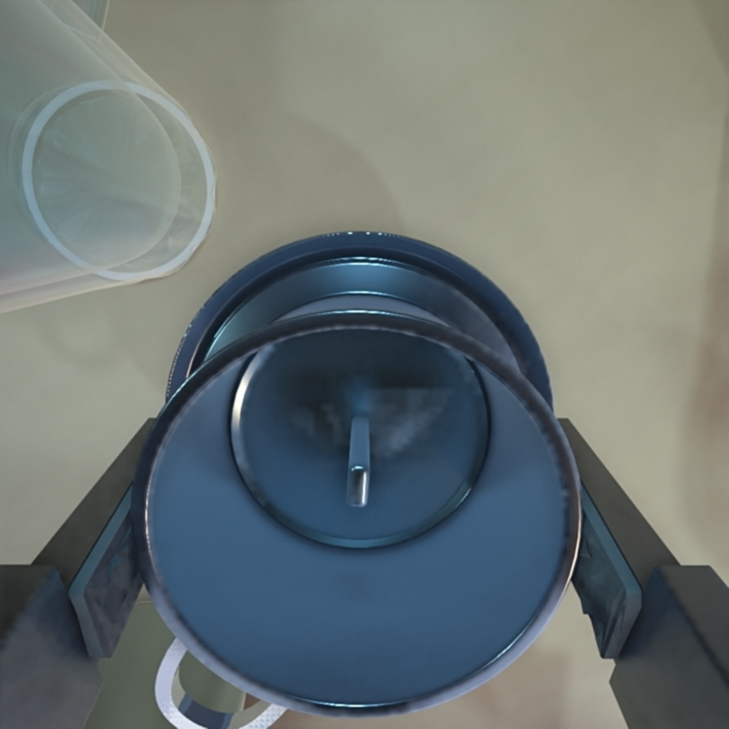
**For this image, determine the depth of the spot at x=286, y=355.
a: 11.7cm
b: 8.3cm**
a: 11.7cm

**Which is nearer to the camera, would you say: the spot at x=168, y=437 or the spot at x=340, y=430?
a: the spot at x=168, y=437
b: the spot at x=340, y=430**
a: the spot at x=168, y=437

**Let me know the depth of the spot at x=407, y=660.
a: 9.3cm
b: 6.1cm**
a: 9.3cm

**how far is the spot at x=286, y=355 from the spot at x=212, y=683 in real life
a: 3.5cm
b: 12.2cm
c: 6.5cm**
b: 12.2cm

